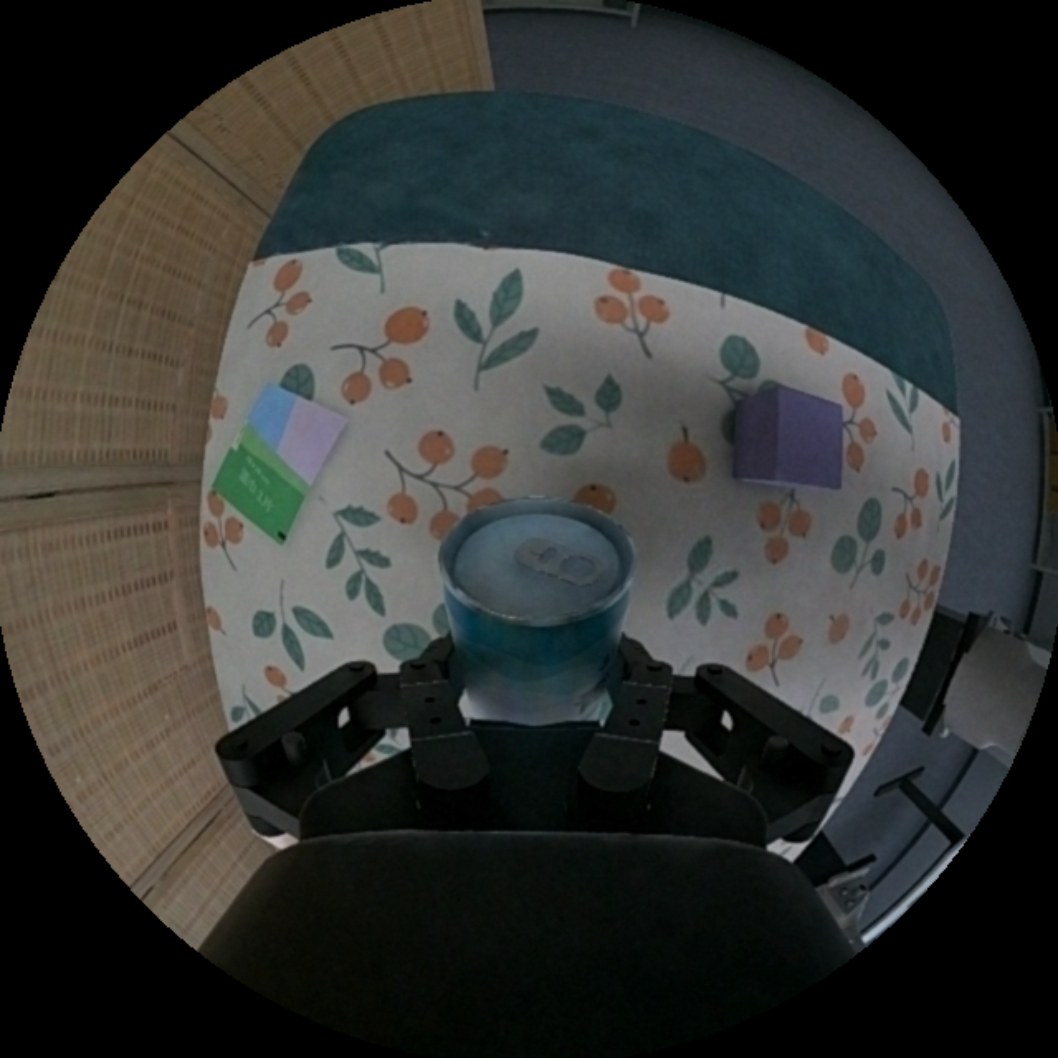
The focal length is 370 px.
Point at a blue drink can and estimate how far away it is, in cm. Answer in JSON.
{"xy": [529, 642], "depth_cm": 8.4}
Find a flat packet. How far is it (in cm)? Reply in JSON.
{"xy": [270, 465], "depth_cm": 21.8}
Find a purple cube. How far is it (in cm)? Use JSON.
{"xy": [807, 442], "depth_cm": 15.6}
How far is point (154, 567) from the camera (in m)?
0.294
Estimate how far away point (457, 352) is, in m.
0.208
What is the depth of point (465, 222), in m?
0.195
